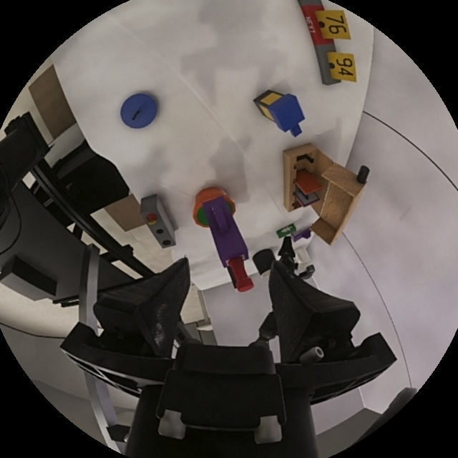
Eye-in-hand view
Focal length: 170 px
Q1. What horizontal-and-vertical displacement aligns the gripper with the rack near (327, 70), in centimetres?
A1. right 17.0 centimetres, up 27.5 centimetres

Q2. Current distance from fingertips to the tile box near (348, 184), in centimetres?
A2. about 26.5 centimetres

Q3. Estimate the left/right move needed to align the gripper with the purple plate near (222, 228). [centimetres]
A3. left 1.1 centimetres

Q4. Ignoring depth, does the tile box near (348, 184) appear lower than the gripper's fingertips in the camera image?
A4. no

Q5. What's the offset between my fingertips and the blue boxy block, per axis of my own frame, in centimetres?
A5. right 6.1 centimetres, up 14.9 centimetres, forward 12.2 centimetres

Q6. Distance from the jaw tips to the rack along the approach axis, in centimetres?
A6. about 16.5 centimetres

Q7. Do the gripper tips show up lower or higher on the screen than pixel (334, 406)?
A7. higher

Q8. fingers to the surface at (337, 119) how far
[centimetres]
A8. about 41.1 centimetres

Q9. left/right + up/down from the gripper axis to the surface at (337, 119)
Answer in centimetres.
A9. right 24.2 centimetres, up 20.9 centimetres

